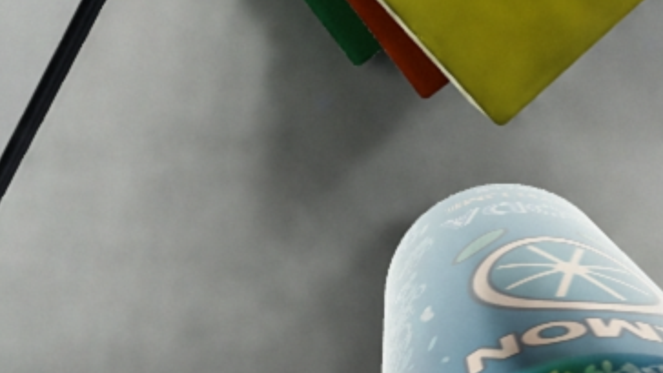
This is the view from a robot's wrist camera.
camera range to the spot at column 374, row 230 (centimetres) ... 31
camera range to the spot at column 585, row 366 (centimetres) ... 12
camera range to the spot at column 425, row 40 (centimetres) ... 15
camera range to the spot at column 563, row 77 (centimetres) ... 30
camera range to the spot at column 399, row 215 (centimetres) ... 31
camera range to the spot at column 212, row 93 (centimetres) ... 31
